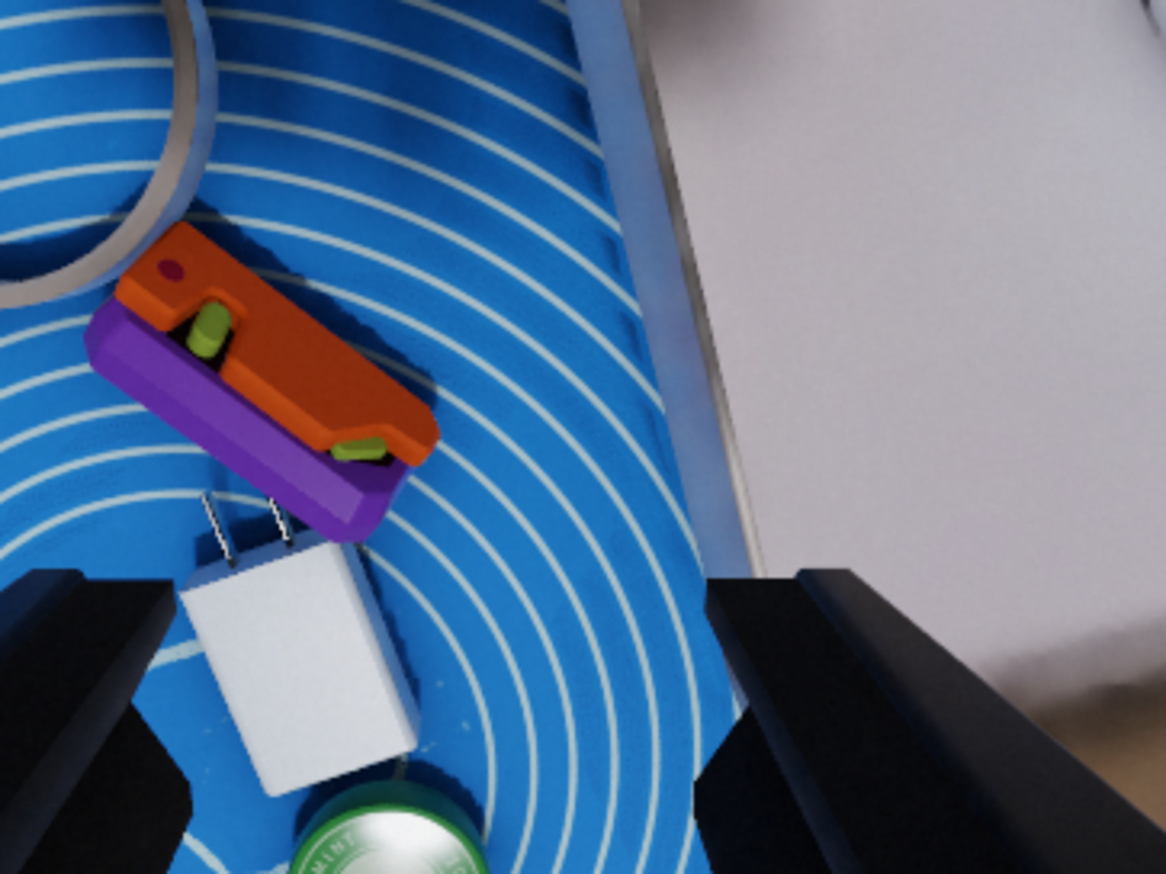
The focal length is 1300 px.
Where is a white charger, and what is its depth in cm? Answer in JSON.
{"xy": [342, 711], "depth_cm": 27.1}
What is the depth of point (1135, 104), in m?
0.26
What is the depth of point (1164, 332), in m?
0.27
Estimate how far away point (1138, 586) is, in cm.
28.8
